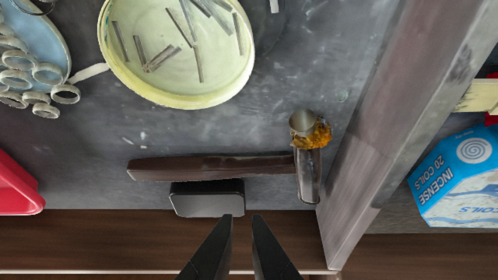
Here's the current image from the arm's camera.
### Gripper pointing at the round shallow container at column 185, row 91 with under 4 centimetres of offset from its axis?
no

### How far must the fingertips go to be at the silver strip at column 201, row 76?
approximately 13.9 centimetres

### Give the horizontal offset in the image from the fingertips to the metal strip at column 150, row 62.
7.3 centimetres left

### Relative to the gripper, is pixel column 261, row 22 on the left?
no

